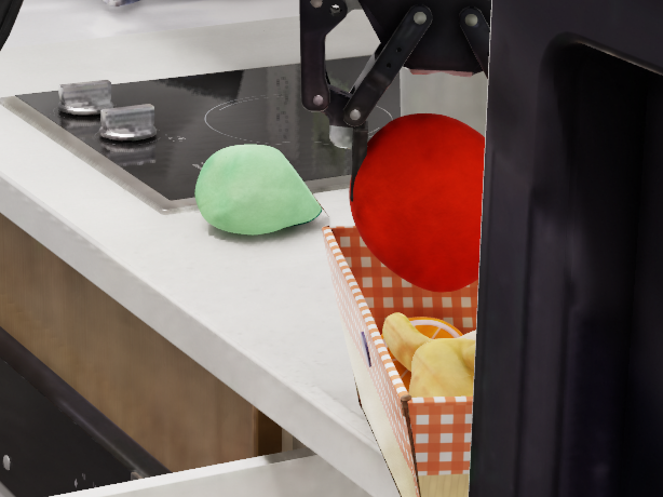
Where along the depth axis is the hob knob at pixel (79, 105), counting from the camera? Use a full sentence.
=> The range from the camera to the hob knob at pixel (79, 105) is 1.98 m.
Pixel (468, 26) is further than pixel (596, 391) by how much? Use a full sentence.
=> Compared with pixel (596, 391), pixel (468, 26) is farther from the lens by 0.30 m.
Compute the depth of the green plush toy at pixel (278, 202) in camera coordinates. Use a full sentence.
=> From the lens, the green plush toy at pixel (278, 202) is about 1.71 m away.
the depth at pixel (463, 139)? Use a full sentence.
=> In this image, the depth of pixel (463, 139) is roughly 1.26 m.
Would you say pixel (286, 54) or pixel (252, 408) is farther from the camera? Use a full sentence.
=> Comparing pixel (252, 408) and pixel (286, 54), the more distant object is pixel (286, 54).
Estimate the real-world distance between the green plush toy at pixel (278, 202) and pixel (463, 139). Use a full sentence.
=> The green plush toy at pixel (278, 202) and pixel (463, 139) are 0.46 m apart.
